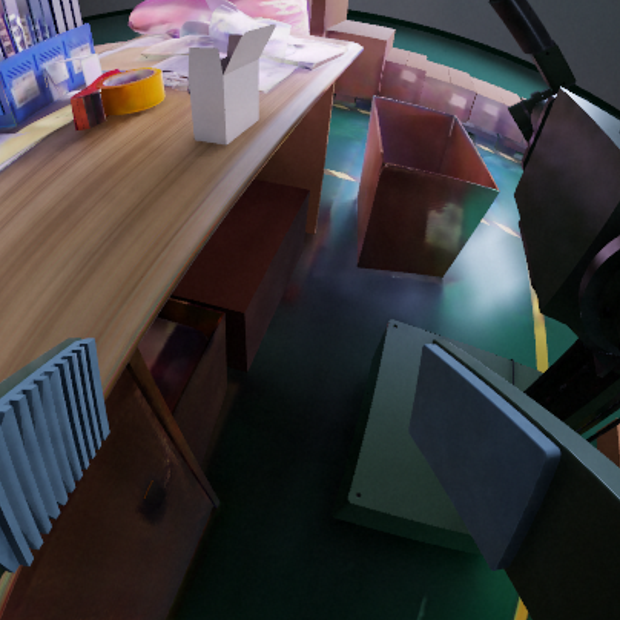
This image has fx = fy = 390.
The spot at pixel (430, 194) — depth? -> The depth is 46.3 inches.
the small white carton at (209, 77) further than 34 inches from cam
True or false? -> false
is the brown cardboard box at (439, 217) more distant from the lens than the red tape dispenser at (146, 82)
True or false? -> true
What distance is there between the spot at pixel (425, 135) and the small white carton at (209, 77)? -> That's roughly 57.1 inches.
The spot at pixel (608, 161) is less than 20 inches from camera, true? True or false? -> true
Need depth of the spot at pixel (425, 135) from the camera. -> The camera is 62.8 inches from the spot at pixel (425, 135).
How far is the spot at pixel (293, 178) from where the picture was taken? -> 57.2 inches.
